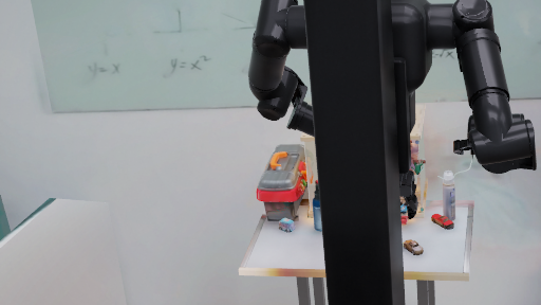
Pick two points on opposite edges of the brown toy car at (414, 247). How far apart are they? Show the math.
Physical size: about 5.9 cm
Edge pixels: (405, 241), (422, 254)
Size in pixels = sqrt((422 - 405)^2 + (254 - 241)^2) = 21 px
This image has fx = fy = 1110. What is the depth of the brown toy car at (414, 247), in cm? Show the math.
Distance from the camera = focal length * physical size / size in pixels = 1110 * 5.9 / 21 = 311.9 cm
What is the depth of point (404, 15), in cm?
236.1
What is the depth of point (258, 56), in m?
2.610
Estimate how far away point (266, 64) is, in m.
2.626
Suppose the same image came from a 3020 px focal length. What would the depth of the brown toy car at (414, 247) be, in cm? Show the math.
Distance from the camera = focal length * physical size / size in pixels = 3020 * 5.9 / 21 = 848.5 cm
